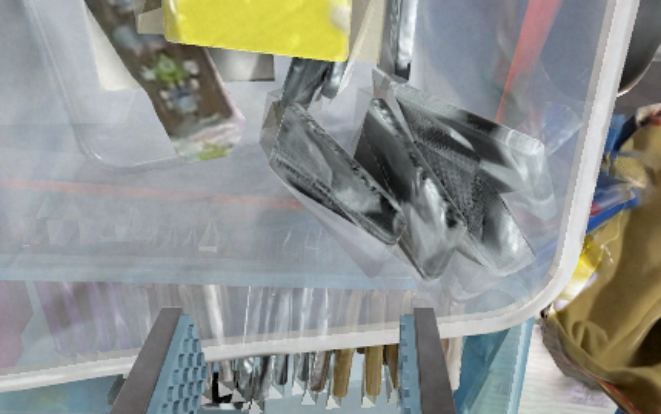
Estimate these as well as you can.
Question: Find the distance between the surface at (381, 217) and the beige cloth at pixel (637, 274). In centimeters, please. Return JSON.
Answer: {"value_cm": 20.2}

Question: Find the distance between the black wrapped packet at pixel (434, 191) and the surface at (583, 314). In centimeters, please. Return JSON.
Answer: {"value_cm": 22.3}

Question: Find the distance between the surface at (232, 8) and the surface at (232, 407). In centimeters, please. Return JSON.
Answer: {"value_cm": 24.2}

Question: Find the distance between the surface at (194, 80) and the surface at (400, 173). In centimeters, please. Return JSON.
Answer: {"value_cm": 9.6}

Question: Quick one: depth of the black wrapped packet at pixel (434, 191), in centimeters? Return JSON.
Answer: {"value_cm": 17.5}

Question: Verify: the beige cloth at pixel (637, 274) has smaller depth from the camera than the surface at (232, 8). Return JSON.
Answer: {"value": false}

